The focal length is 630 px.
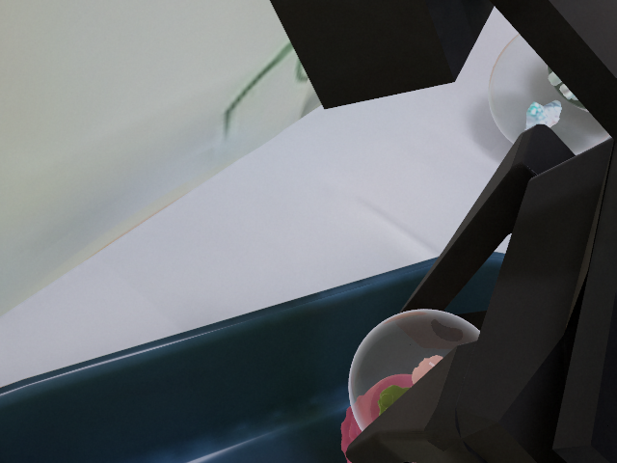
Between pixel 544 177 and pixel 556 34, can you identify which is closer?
pixel 556 34

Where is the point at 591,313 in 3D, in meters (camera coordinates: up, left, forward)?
(-0.013, -0.044, 0.098)

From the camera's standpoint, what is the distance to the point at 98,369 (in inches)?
7.56

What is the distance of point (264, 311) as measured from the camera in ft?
0.695

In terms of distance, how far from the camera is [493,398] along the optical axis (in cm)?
10.4

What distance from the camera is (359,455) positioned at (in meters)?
0.169

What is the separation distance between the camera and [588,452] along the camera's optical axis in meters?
0.082

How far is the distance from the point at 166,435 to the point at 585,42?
0.194m

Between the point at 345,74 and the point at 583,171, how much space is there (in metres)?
0.064

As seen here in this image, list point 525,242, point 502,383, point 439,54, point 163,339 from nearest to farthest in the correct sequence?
point 439,54 < point 502,383 < point 525,242 < point 163,339

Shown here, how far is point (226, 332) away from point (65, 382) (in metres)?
0.050

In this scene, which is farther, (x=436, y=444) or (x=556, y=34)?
(x=436, y=444)

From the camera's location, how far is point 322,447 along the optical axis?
0.246m

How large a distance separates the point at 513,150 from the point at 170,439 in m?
0.157

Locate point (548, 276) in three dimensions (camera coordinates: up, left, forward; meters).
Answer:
(-0.008, -0.045, 0.120)

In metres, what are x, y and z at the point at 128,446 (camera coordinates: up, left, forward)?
(-0.075, 0.063, 0.223)

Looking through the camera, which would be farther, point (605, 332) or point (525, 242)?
point (525, 242)

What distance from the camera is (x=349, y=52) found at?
0.298 ft

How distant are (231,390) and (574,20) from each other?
177 millimetres

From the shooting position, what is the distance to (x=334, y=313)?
0.224 m

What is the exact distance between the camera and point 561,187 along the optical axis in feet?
0.438

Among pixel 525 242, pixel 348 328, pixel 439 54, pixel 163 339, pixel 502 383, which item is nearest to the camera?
pixel 439 54

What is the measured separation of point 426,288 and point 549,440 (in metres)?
0.087
